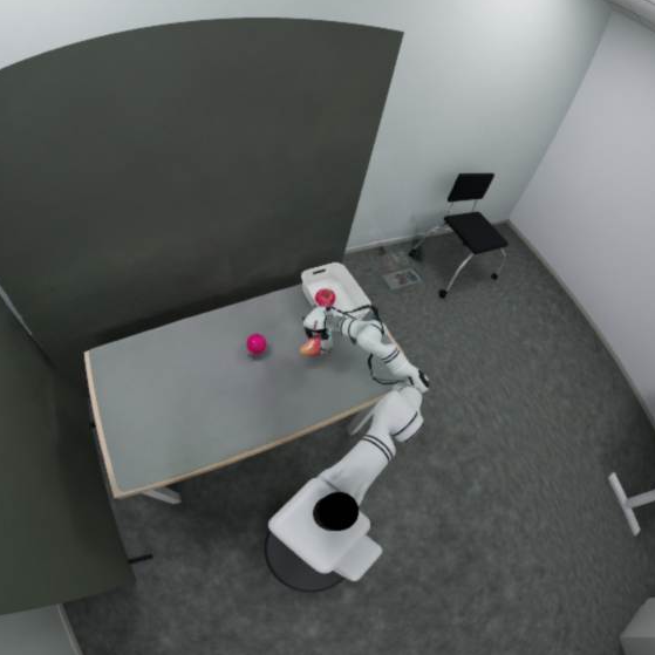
**Which is further into the scene, the office chair at x=476, y=237 or the surface at x=79, y=234? Answer in a sentence.**
Checking the office chair at x=476, y=237 against the surface at x=79, y=234, the farther from the camera turns out to be the office chair at x=476, y=237.

**What's the range from the camera to the surface at x=442, y=477? Answer in a sentence.**
The surface at x=442, y=477 lies at roughly 1919mm from the camera.

**What's the camera's distance to the surface at x=364, y=332? Answer in a sentence.**
From the lens, the surface at x=364, y=332 is about 994mm away.

**What's the distance from my viewpoint to the surface at x=233, y=234? Answer in a sentence.**
The image puts the surface at x=233, y=234 at a depth of 1352mm.

**What distance is there between the surface at x=233, y=234 and the office chair at x=476, y=237? Answer in a sentence.**
The estimated distance from the office chair at x=476, y=237 to the surface at x=233, y=234 is 1949mm.

**How far is the surface at x=34, y=62 from where the picture was taken? Answer in a sentence.**
The image puts the surface at x=34, y=62 at a depth of 461mm.

**Give me the depth of the surface at x=322, y=216. Answer in a sentence.**
The distance between the lens and the surface at x=322, y=216 is 1511mm.

**The surface at x=364, y=332 and the surface at x=34, y=62: distance? Answer in a sentence.**
The surface at x=364, y=332 and the surface at x=34, y=62 are 1200mm apart.

